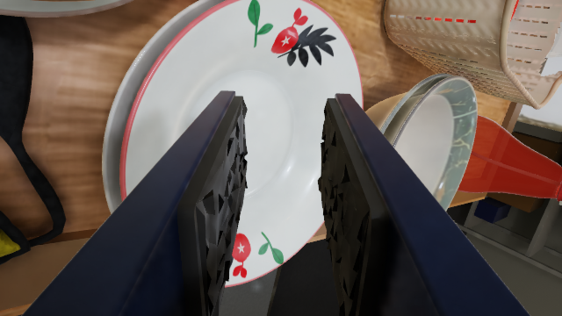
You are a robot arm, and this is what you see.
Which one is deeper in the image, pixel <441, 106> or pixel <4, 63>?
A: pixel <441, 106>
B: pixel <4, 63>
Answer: A
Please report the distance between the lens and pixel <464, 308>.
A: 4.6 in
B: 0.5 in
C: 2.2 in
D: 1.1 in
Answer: D
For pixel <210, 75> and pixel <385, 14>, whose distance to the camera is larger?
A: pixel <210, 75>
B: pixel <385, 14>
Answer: B
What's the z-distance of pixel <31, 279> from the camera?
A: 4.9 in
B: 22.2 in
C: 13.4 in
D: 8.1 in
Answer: D
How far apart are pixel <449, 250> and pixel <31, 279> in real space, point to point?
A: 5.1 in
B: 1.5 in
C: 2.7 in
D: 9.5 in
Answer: D
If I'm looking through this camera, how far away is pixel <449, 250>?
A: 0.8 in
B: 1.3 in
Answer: B
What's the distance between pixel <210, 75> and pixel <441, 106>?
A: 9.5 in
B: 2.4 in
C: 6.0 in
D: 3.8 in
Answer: A
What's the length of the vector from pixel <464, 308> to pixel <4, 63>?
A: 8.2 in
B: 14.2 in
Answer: A
